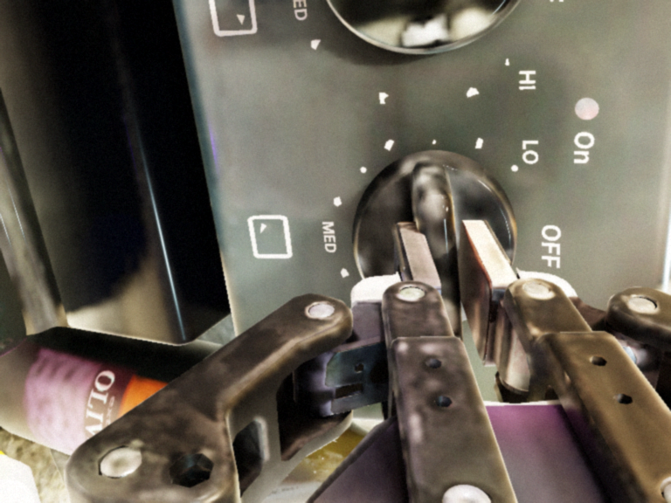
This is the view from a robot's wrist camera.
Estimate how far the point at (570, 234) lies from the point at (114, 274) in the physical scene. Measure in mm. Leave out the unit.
204
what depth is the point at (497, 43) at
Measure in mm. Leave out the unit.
161
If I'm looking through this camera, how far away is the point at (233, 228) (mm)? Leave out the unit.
197
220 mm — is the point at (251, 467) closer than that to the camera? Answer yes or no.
yes
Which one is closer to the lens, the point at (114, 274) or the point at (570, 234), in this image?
point at (570, 234)
